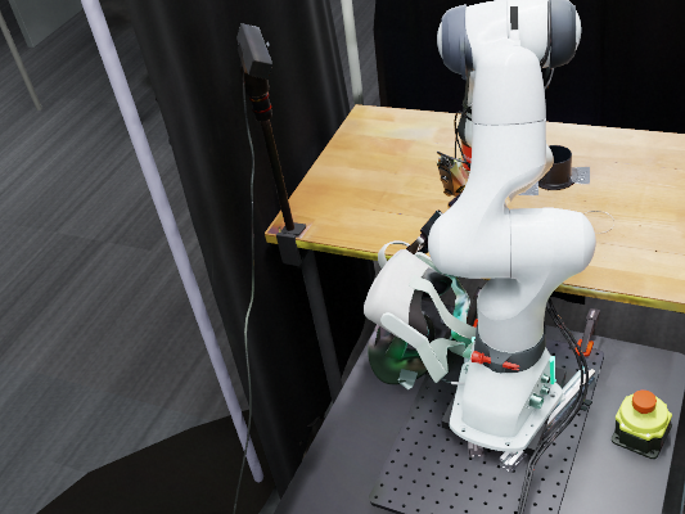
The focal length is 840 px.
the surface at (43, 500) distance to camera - 2.58 metres.
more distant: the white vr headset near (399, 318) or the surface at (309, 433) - The surface at (309, 433).
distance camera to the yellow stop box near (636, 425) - 1.42 metres.
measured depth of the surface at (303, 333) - 2.42 metres.
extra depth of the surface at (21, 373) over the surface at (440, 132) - 0.76 metres.
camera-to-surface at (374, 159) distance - 2.20 metres.
